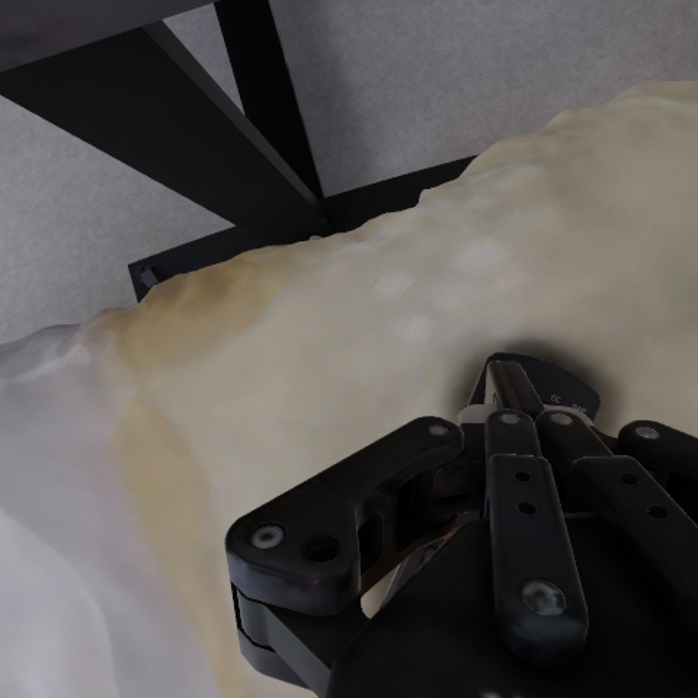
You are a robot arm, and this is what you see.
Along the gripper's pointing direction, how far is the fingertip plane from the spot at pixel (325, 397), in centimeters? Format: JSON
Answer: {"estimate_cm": 3.1}
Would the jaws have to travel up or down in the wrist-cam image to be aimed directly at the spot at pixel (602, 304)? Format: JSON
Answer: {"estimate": "up"}
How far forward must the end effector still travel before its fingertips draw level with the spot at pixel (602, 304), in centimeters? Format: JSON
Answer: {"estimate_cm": 4.4}
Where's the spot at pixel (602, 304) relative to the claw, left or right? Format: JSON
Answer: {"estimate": "right"}
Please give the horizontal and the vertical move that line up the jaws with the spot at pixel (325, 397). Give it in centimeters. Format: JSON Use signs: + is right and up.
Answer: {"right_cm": -6.6, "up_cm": -2.0}
